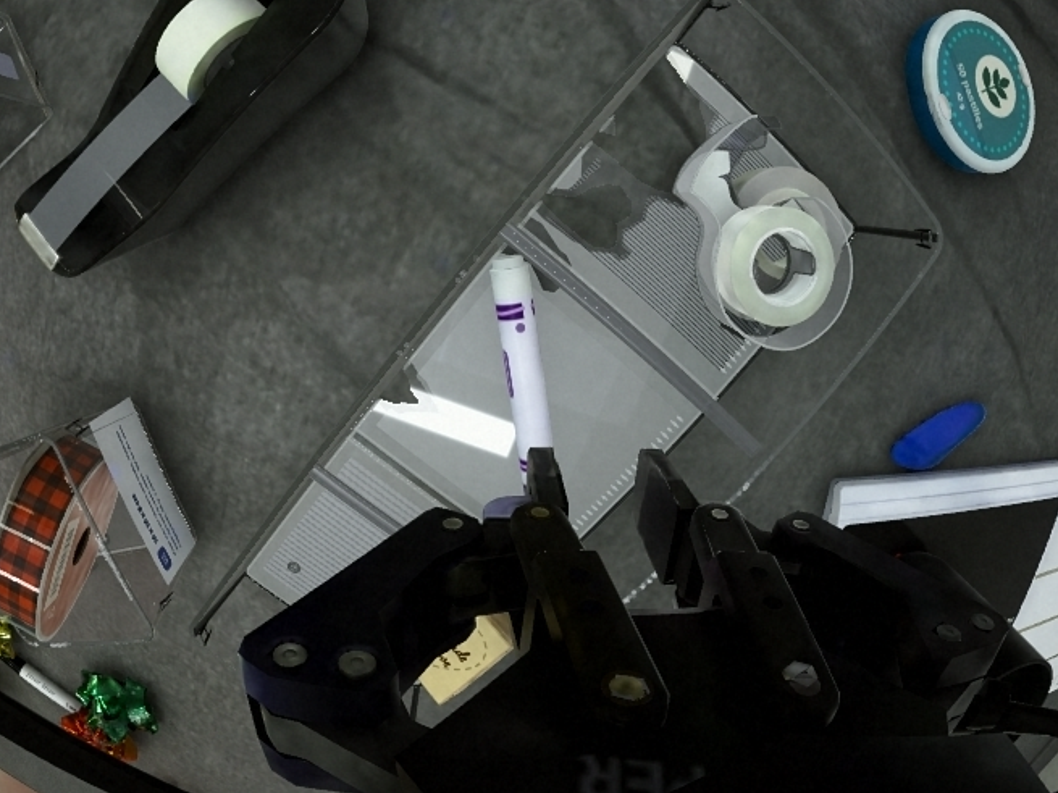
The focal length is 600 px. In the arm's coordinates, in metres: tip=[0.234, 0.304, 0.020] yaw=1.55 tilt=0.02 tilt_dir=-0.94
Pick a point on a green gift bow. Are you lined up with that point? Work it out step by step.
Green gift bow: at (130, 704)
Going straight down, the gripper lands at: (566, 392)
Error right in the picture ≈ -0.251 m
Error up in the picture ≈ -0.223 m
Picture right, in the arm's axes = (cos(yaw), sin(yaw)) = (cos(1.55), sin(1.55)) = (0.021, 1.000)
Picture up, in the arm's axes = (-sin(yaw), cos(yaw)) = (-1.000, 0.021)
Move = error right * picture right + error up * picture up = -0.251 * (0.021, 1.000) + (-0.223) * (-1.000, 0.021) = (0.218, -0.256) m
Goal = tip + move = (0.234, 0.304) + (0.218, -0.256) = (0.452, 0.048) m
Length of the move = sqrt(0.218^2 + (-0.256)^2) = 0.336 m
Lined up (within 0.02 m)? 0.336 >= 0.02, so no
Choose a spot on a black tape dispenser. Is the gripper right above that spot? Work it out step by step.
Black tape dispenser: at (312, 28)
Going straight down, the gripper lands at: (566, 392)
Error right in the picture ≈ -0.092 m
Error up in the picture ≈ 0.131 m
Picture right, in the arm's axes = (cos(yaw), sin(yaw)) = (cos(1.55), sin(1.55)) = (0.021, 1.000)
Picture up, in the arm's axes = (-sin(yaw), cos(yaw)) = (-1.000, 0.021)
Move = error right * picture right + error up * picture up = -0.092 * (0.021, 1.000) + 0.131 * (-1.000, 0.021) = (-0.133, -0.089) m
Goal = tip + move = (0.234, 0.304) + (-0.133, -0.089) = (0.101, 0.215) m
Length of the move = sqrt((-0.133)^2 + (-0.089)^2) = 0.160 m
Lined up (within 0.02 m)? 0.160 >= 0.02, so no
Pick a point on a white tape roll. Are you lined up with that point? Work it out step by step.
White tape roll: at (790, 328)
Going straight down, the gripper lands at: (566, 392)
Error right in the picture ≈ 0.086 m
Error up in the picture ≈ 0.038 m
Picture right, in the arm's axes = (cos(yaw), sin(yaw)) = (cos(1.55), sin(1.55)) = (0.021, 1.000)
Picture up, in the arm's axes = (-sin(yaw), cos(yaw)) = (-1.000, 0.021)
Move = error right * picture right + error up * picture up = 0.086 * (0.021, 1.000) + 0.038 * (-1.000, 0.021) = (-0.036, 0.087) m
Goal = tip + move = (0.234, 0.304) + (-0.036, 0.087) = (0.198, 0.391) m
Length of the move = sqrt((-0.036)^2 + 0.087^2) = 0.094 m
Lined up (within 0.02 m)? 0.094 >= 0.02, so no
